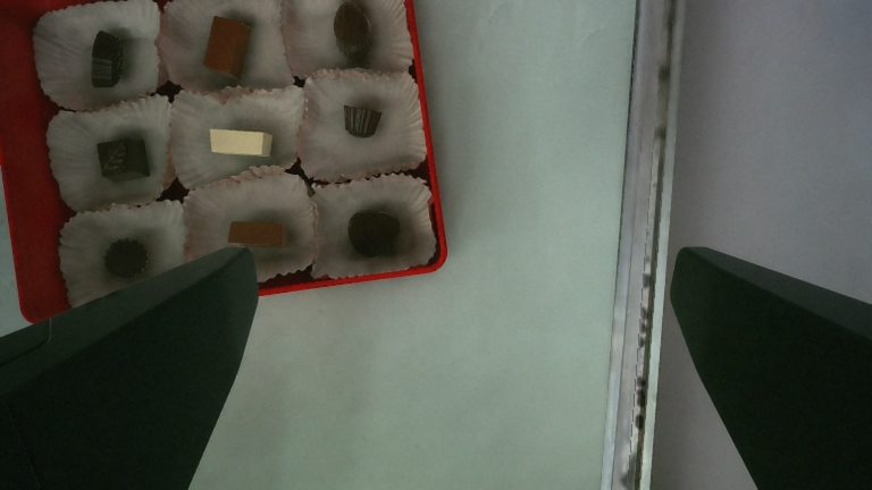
how far left-right is the dark brown chocolate at pixel column 357, row 125 relative to the hand
A rough figure will do.
Something like 6 cm left.
Tell me how to nudge the arm so it's aiming right at the brown rectangular chocolate at pixel column 223, row 50. A rough figure will do.
Move the gripper 14 cm left and 0 cm up.
So how far away from us is the brown rectangular chocolate at pixel column 223, row 50 in this picture? A rough figure will do.
I'd say 37 cm.
For a student exercise: find the displacement, in the gripper frame, from the fingertips to the surface at column 506, row 364. A rough figure will do.
About 4 cm right, 19 cm down and 23 cm forward.
Shift needed to aim at the surface at column 441, row 36, excluding any forward motion? A rough figure will do.
Adjust 0 cm left and 1 cm up.
How far left or right should I steer the arm to line up with the brown chocolate at pixel column 240, row 230? A rough figure will do.
Maybe 13 cm left.
Should the end effector go left or right so it's aligned with the white paper cup at pixel column 262, row 116?
Easy: left.
